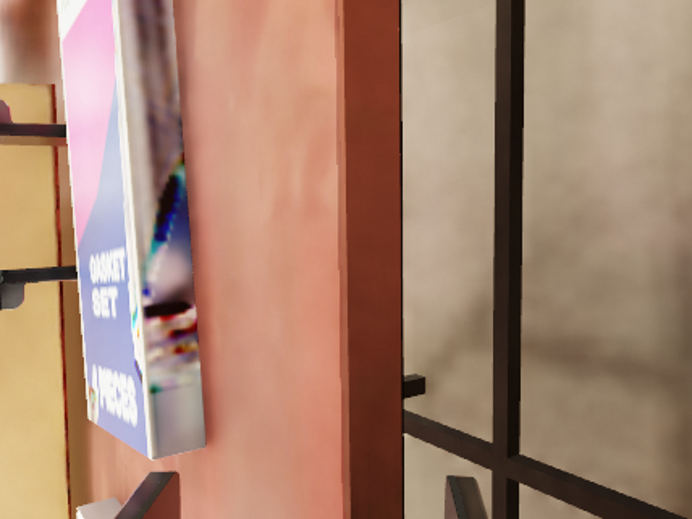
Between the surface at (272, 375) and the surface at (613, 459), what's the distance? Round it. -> ~48 inches
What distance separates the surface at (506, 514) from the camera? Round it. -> ~45 inches
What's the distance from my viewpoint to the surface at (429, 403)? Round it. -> ~65 inches
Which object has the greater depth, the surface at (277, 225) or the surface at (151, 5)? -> the surface at (151, 5)
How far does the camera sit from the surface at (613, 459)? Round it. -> ~48 inches
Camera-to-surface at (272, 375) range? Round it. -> ~8 inches
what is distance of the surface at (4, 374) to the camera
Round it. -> ~15 inches
